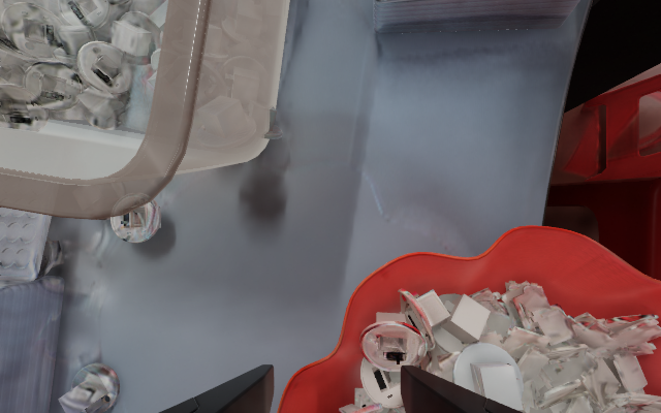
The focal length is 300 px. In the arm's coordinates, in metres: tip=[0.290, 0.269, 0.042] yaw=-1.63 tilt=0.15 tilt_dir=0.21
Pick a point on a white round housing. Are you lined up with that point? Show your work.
White round housing: pixel (410, 349)
Going straight down, the gripper lands at: (338, 343)
Offset right in the picture ≈ 0.036 m
Offset up in the picture ≈ -0.009 m
Picture right, in the arm's axes = (cos(yaw), sin(yaw)) = (cos(-1.63), sin(-1.63)) = (-0.059, -0.998)
Picture up, in the arm's axes = (-sin(yaw), cos(yaw)) = (0.998, -0.059)
Move = offset right × picture right + offset up × picture up = 0.036 × (-0.059, -0.998) + (-0.009) × (0.998, -0.059) = (-0.011, -0.035) m
New position = tip + move = (0.290, 0.269) + (-0.011, -0.035) = (0.279, 0.234) m
Length of the move = √((-0.011)² + (-0.035)²) = 0.037 m
Lined up (within 0.02 m)? 0.037 ≥ 0.02, so no
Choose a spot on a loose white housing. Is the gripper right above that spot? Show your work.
Loose white housing: pixel (90, 399)
Going straight down, the gripper lands at: (338, 343)
Offset right in the picture ≈ -0.158 m
Offset up in the picture ≈ -0.057 m
Picture right, in the arm's axes = (cos(yaw), sin(yaw)) = (cos(-1.63), sin(-1.63)) = (-0.059, -0.998)
Picture up, in the arm's axes = (-sin(yaw), cos(yaw)) = (0.998, -0.059)
Move = offset right × picture right + offset up × picture up = -0.158 × (-0.059, -0.998) + (-0.057) × (0.998, -0.059) = (-0.048, 0.161) m
New position = tip + move = (0.290, 0.269) + (-0.048, 0.161) = (0.242, 0.430) m
Length of the move = √((-0.048)² + 0.161²) = 0.168 m
Lined up (within 0.02 m)? 0.168 ≥ 0.02, so no
